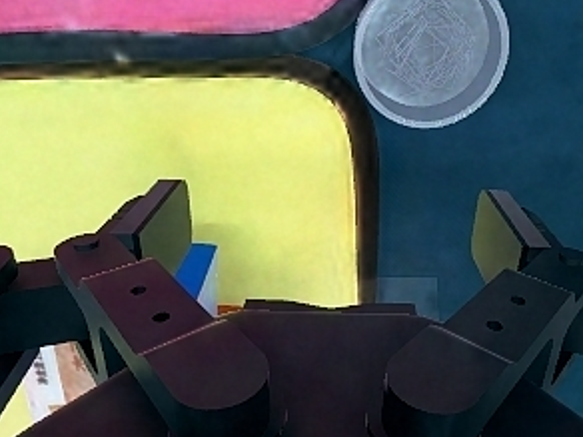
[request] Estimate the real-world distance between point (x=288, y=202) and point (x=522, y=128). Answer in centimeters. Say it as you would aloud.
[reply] Twelve centimetres
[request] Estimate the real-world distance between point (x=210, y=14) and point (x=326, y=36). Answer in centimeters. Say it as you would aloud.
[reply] Five centimetres
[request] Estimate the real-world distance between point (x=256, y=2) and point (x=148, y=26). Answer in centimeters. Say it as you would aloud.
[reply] Five centimetres
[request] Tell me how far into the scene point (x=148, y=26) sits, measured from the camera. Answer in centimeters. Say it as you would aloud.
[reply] Twenty-one centimetres
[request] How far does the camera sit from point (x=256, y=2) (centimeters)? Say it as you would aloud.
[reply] Twenty centimetres
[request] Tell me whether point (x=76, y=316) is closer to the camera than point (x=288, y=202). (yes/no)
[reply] Yes
